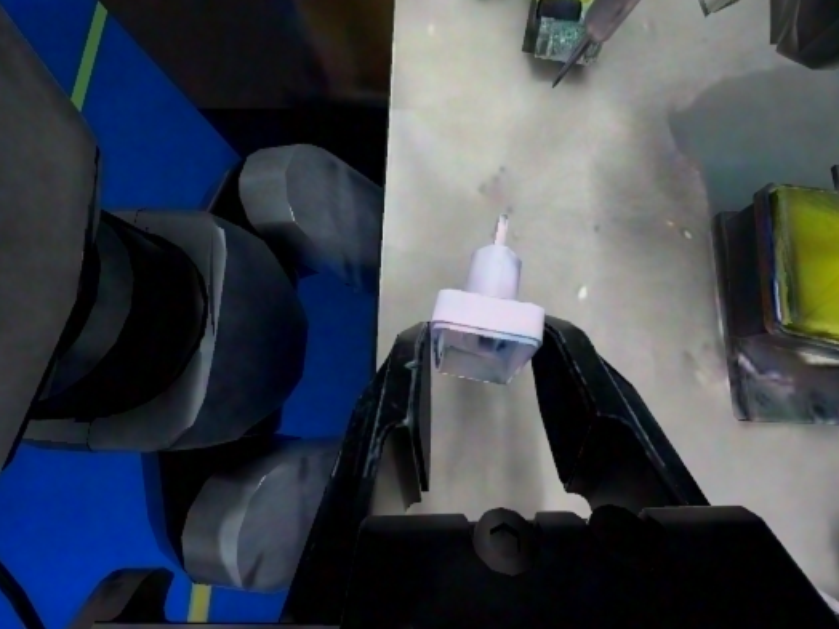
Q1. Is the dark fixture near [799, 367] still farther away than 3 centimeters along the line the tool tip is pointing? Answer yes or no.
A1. No

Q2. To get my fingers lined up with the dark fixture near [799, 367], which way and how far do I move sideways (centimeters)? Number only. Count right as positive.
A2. +14.9

